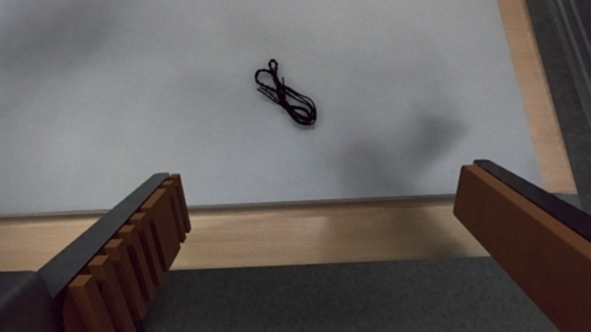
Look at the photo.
pixel (30, 41) camera distance	29 centimeters
viewer distance to pixel (308, 195)	24 centimeters
pixel (426, 84) distance from pixel (277, 144)	14 centimeters
estimated 3D distance, pixel (184, 79) to pixel (30, 41)	16 centimeters
pixel (184, 79) camera distance	27 centimeters
pixel (252, 171) distance from viewpoint	25 centimeters
pixel (308, 195) distance from pixel (252, 171)	5 centimeters
pixel (426, 84) depth	26 centimeters
